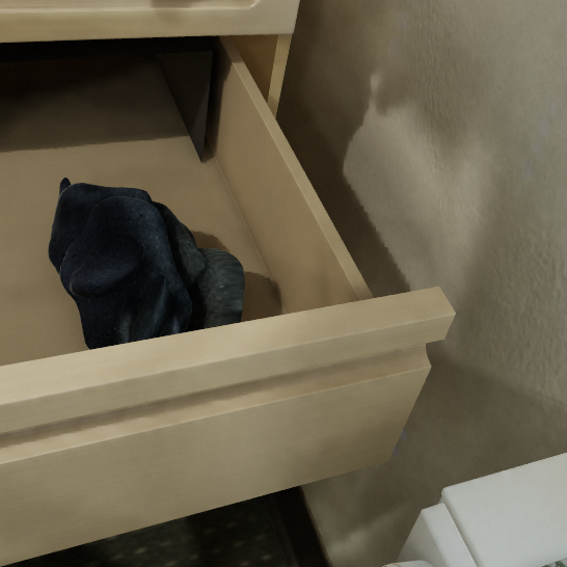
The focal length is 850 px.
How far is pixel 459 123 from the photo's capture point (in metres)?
0.571

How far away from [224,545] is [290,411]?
654 millimetres

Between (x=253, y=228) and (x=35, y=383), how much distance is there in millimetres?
252

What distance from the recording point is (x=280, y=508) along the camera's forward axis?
3.369ft

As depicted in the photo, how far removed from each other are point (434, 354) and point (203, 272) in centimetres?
23.9

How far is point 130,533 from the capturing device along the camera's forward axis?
1.024m

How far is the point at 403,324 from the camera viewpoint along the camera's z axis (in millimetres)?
403

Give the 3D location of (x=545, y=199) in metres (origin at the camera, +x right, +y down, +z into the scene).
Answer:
(0.157, -0.050, 0.498)

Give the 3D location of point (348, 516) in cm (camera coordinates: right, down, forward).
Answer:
(6.5, 22.8, 85.3)

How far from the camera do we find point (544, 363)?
52.3 centimetres

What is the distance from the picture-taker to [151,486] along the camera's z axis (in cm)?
43.2

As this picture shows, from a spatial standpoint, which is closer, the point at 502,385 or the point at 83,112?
the point at 502,385

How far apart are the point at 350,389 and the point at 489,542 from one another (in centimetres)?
9.7

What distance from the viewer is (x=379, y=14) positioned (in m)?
0.652

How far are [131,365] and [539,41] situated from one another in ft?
0.983

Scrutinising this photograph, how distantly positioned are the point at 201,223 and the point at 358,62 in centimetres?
21.4

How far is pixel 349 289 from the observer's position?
1.454ft

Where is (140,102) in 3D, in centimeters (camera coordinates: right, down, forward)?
(-11.2, -14.3, 67.2)

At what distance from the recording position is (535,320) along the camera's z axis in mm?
526

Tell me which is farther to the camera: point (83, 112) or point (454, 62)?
point (83, 112)
